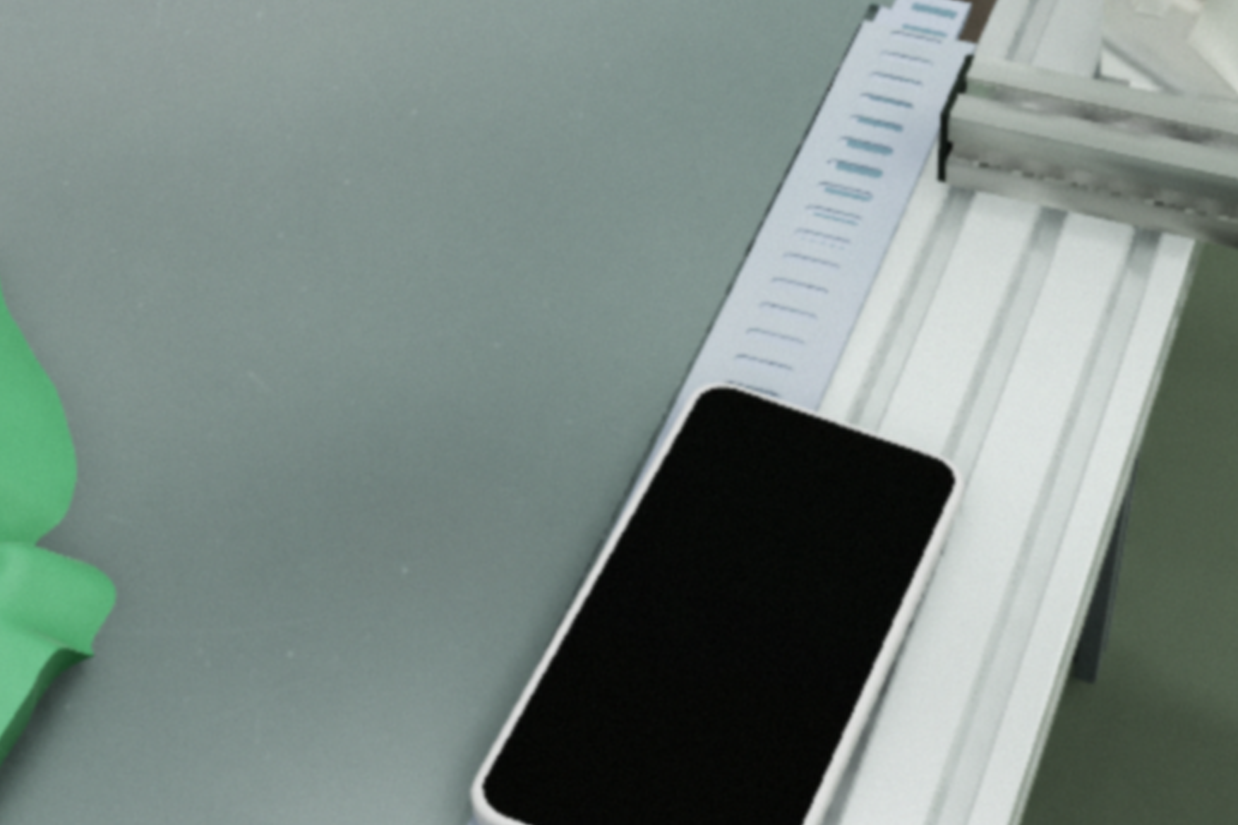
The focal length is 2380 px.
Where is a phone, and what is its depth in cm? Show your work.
Location: (708, 634)
Edge pixels: (583, 587), (868, 712)
Apparent size = sqrt((868 - 583)^2 + (712 - 587)^2) = 311 px
Real size: about 8.2 cm
Distance = focal length * real size / apparent size = 2380 * 8.2 / 311 = 62.8 cm
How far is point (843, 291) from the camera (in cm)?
72.0
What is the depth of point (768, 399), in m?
0.677
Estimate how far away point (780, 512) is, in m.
0.650
